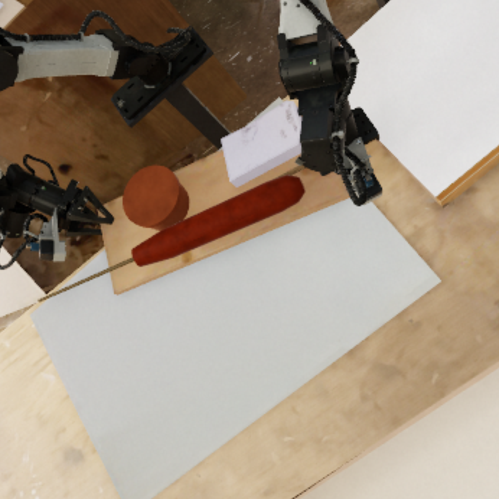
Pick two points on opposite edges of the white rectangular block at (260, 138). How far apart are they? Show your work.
Actual size ≈ 8.5 cm
Endpoints: (252, 122), (275, 166)
Size in the image = √((275 − 252)² + (166 − 122)²) = 50 px
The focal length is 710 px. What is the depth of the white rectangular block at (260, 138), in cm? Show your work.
Depth = focal length × actual size / size in the image = 710 × 8.5 / 50 = 120.7 cm
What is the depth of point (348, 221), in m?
1.108
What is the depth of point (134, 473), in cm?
117.2
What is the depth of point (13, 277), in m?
2.015
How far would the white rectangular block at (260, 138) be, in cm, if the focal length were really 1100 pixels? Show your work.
Depth = focal length × actual size / size in the image = 1100 × 8.5 / 50 = 187.0 cm
